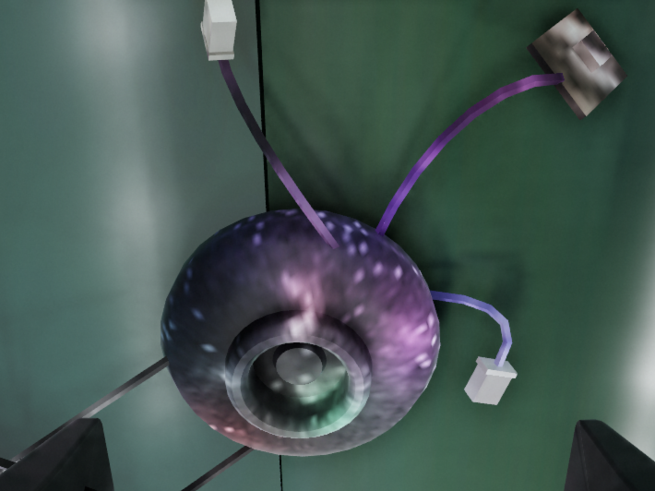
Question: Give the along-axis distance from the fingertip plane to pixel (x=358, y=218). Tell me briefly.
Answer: About 1.4 inches.

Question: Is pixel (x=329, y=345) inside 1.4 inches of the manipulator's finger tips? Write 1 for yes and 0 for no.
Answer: 1

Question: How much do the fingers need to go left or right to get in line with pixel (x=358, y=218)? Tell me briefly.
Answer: For pixel (x=358, y=218): 0.1 inches to the right.

